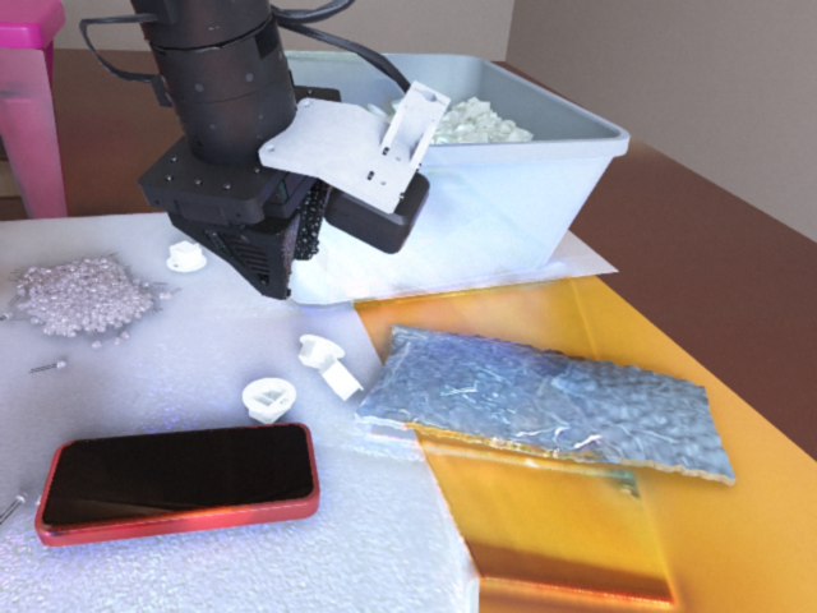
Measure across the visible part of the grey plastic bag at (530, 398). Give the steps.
Physical size ≈ 22.0 cm
Endpoints: (380, 371), (718, 434)
Size in the image = √((718 − 380)² + (434 − 371)²) = 344 px
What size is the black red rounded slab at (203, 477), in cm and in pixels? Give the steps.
Physical size ≈ 13.7 cm
Endpoints: (41, 496), (316, 465)
Size in the image = √((316 − 41)² + (496 − 465)²) = 277 px
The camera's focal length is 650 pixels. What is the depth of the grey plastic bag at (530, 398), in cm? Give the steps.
Distance = focal length × physical size ÷ size in the image = 650 × 22.0 ÷ 344 = 41.6 cm
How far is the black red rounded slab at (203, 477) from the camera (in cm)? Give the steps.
Distance = focal length × physical size ÷ size in the image = 650 × 13.7 ÷ 277 = 32.1 cm
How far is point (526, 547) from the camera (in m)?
0.344
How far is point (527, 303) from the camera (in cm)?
56.0
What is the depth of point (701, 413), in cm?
42.9
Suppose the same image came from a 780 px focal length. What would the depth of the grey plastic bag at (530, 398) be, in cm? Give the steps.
Distance = focal length × physical size ÷ size in the image = 780 × 22.0 ÷ 344 = 49.9 cm
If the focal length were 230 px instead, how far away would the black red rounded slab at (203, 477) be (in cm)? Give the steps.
Distance = focal length × physical size ÷ size in the image = 230 × 13.7 ÷ 277 = 11.4 cm
